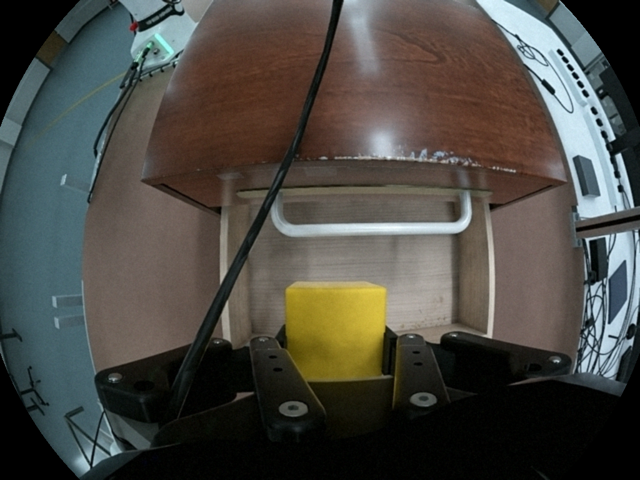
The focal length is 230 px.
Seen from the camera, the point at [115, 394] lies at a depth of 3.1 cm.
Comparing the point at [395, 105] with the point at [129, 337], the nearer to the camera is the point at [395, 105].
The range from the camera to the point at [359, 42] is 13.4 cm.
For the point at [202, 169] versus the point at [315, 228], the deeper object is the point at [315, 228].
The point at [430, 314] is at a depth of 28.8 cm.
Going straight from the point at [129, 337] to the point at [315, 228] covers 44.4 cm.
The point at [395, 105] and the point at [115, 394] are 18.2 cm apart.
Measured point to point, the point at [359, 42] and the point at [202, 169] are 15.0 cm apart.
